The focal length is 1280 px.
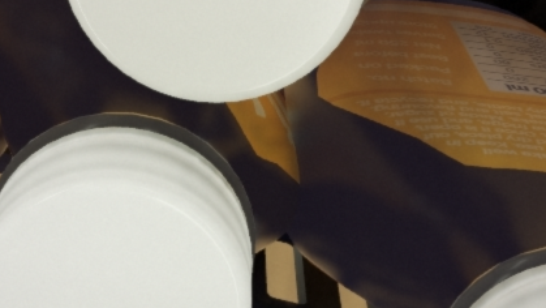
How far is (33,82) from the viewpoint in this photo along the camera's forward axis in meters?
0.204

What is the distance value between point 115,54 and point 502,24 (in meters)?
0.164

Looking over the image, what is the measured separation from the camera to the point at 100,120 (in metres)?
0.176

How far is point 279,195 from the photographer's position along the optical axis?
230mm

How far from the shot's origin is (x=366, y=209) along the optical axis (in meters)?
0.226

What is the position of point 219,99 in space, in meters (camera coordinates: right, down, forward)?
(-0.006, -0.007, 0.155)

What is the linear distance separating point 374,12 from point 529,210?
3.85 inches

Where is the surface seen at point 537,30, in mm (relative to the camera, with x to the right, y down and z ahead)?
(63, -29, 304)

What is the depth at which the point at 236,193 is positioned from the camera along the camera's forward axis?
0.181 meters

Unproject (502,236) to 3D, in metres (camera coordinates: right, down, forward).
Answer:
(0.037, 0.013, 0.205)

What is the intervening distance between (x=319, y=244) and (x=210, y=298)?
77 mm

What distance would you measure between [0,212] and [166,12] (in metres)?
0.036

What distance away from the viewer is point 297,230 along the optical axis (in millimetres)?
246

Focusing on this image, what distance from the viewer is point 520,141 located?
227 millimetres

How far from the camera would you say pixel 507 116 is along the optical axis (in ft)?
0.776

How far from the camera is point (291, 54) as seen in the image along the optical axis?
153mm
